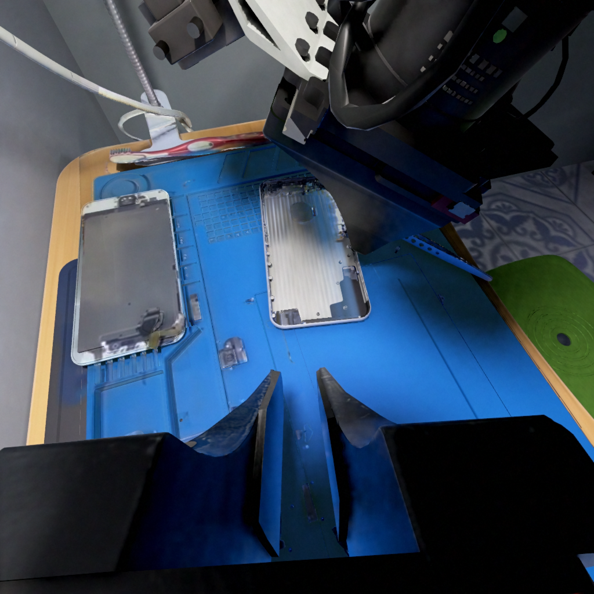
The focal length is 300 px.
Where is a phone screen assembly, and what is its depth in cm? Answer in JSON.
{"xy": [134, 255], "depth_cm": 23.9}
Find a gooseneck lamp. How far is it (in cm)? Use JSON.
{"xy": [154, 96], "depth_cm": 31.1}
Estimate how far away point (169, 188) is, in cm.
29.2
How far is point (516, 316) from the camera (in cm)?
49.8
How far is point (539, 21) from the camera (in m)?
0.082
